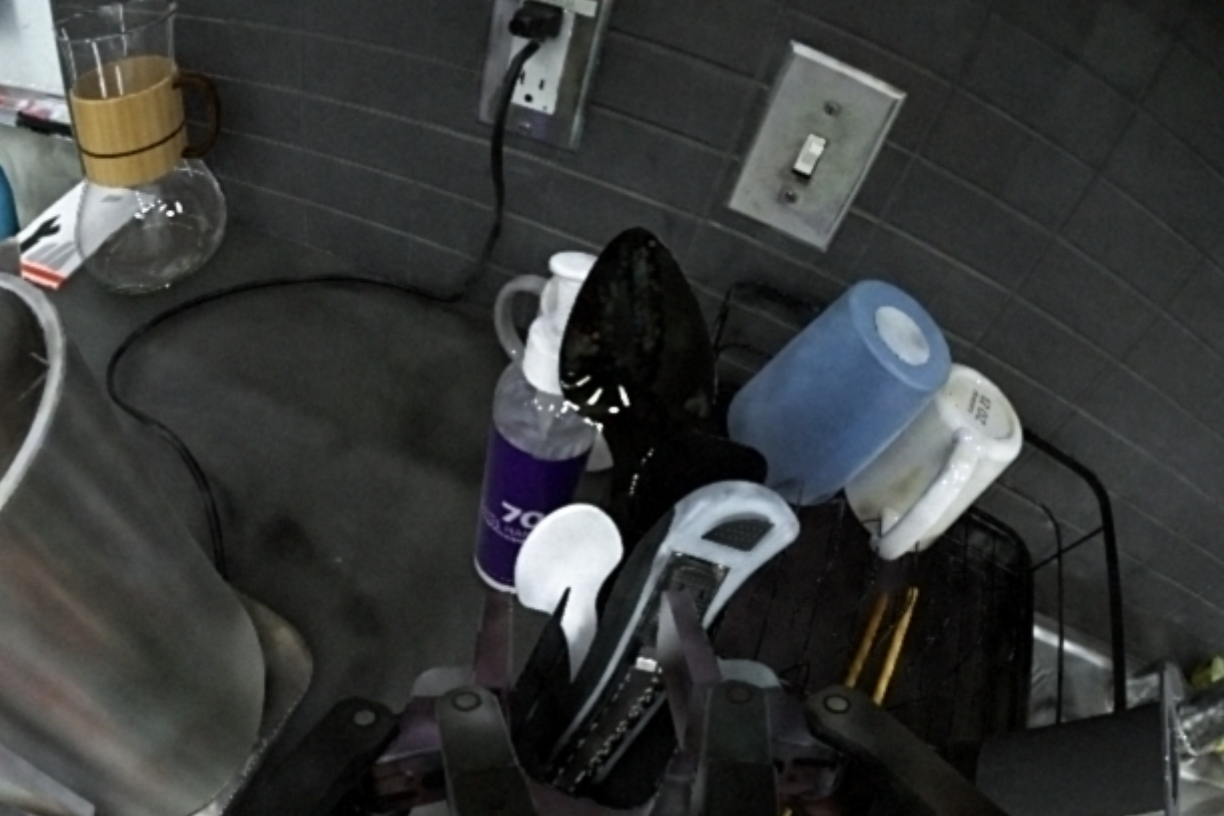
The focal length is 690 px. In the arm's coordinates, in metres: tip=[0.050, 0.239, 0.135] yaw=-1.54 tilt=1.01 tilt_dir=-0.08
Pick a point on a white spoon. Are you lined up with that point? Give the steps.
White spoon: at (587, 560)
Going straight down, the gripper lands at: (535, 703)
Gap right in the picture ≈ 0.012 m
Gap up in the picture ≈ 0.041 m
Picture right, in the arm's axes = (cos(yaw), sin(yaw)) = (cos(-1.54), sin(-1.54)) = (0.031, -1.000)
Picture up, in the arm's axes = (-sin(yaw), cos(yaw)) = (1.000, 0.031)
Move = gap right × picture right + gap up × picture up = 0.012 × (0.031, -1.000) + 0.041 × (1.000, 0.031) = (0.041, -0.011) m
Target = tip + move = (0.050, 0.239) + (0.041, -0.011) = (0.091, 0.228) m
Length of the move = √(0.041² + (-0.011)²) = 0.042 m
Lined up (within 0.02 m)? 0.042 ≥ 0.02, so no
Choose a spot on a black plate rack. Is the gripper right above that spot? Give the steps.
Black plate rack: at (1120, 662)
Going straight down, the gripper lands at: (535, 703)
Gap right in the picture ≈ 0.336 m
Gap up in the picture ≈ 0.004 m
Picture right, in the arm's axes = (cos(yaw), sin(yaw)) = (cos(-1.54), sin(-1.54)) = (0.031, -1.000)
Picture up, in the arm's axes = (-sin(yaw), cos(yaw)) = (1.000, 0.031)
Move = gap right × picture right + gap up × picture up = 0.336 × (0.031, -1.000) + 0.004 × (1.000, 0.031) = (0.014, -0.336) m
Target = tip + move = (0.050, 0.239) + (0.014, -0.336) = (0.064, -0.097) m
Length of the move = √(0.014² + (-0.336)²) = 0.336 m
Lined up (within 0.02 m)? 0.336 ≥ 0.02, so no
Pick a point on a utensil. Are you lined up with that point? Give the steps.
Utensil: at (648, 399)
Going straight down, the gripper lands at: (535, 703)
Gap right in the picture ≈ 0.033 m
Gap up in the picture ≈ 0.098 m
Picture right, in the arm's axes = (cos(yaw), sin(yaw)) = (cos(-1.54), sin(-1.54)) = (0.031, -1.000)
Picture up, in the arm's axes = (-sin(yaw), cos(yaw)) = (1.000, 0.031)
Move = gap right × picture right + gap up × picture up = 0.033 × (0.031, -1.000) + 0.098 × (1.000, 0.031) = (0.099, -0.030) m
Target = tip + move = (0.050, 0.239) + (0.099, -0.030) = (0.149, 0.209) m
Length of the move = √(0.099² + (-0.030)²) = 0.103 m
Lined up (within 0.02 m)? 0.103 ≥ 0.02, so no
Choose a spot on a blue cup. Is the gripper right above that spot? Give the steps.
Blue cup: at (858, 375)
Going straight down, the gripper lands at: (535, 703)
Gap right in the picture ≈ 0.157 m
Gap up in the picture ≈ 0.152 m
Picture right, in the arm's axes = (cos(yaw), sin(yaw)) = (cos(-1.54), sin(-1.54)) = (0.031, -1.000)
Picture up, in the arm's axes = (-sin(yaw), cos(yaw)) = (1.000, 0.031)
Move = gap right × picture right + gap up × picture up = 0.157 × (0.031, -1.000) + 0.152 × (1.000, 0.031) = (0.157, -0.152) m
Target = tip + move = (0.050, 0.239) + (0.157, -0.152) = (0.207, 0.087) m
Length of the move = √(0.157² + (-0.152)²) = 0.219 m
Lined up (within 0.02 m)? 0.219 ≥ 0.02, so no
